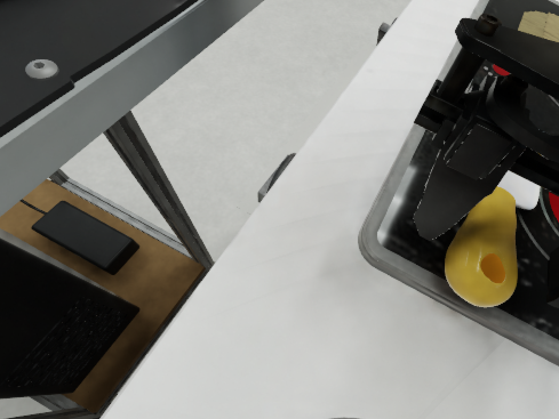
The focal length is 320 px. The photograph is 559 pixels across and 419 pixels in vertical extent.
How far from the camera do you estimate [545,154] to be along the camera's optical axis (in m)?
0.062

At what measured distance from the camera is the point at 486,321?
11.2 cm

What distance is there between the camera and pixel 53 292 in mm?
369

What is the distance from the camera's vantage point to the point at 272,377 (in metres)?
0.111

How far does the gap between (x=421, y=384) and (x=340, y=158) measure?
0.102 m

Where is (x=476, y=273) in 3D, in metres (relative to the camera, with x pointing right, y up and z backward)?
(0.068, -0.022, -0.097)

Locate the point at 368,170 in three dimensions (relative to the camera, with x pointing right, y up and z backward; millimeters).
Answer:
(45, 19, -150)

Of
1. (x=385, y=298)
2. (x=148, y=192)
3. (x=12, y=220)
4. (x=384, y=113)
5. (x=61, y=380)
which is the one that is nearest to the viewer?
(x=385, y=298)

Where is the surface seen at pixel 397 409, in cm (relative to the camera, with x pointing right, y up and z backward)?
(4.2, -7.0, -10.4)

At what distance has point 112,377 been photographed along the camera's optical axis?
1.676ft

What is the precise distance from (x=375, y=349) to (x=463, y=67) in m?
0.097

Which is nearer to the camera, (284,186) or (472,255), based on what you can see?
(472,255)

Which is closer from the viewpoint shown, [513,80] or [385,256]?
[513,80]

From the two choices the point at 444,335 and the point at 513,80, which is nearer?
the point at 513,80

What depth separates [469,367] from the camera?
0.109 m

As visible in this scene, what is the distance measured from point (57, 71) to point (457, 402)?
0.579 feet

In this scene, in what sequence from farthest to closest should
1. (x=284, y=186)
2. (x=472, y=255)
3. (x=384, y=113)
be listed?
(x=384, y=113)
(x=284, y=186)
(x=472, y=255)

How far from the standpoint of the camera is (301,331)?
0.385 ft

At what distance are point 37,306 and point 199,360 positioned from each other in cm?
31.9

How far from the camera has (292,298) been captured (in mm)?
123

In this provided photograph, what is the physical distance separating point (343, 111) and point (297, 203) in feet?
0.203

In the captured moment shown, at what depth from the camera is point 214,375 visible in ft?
0.368

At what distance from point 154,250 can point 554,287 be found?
586mm
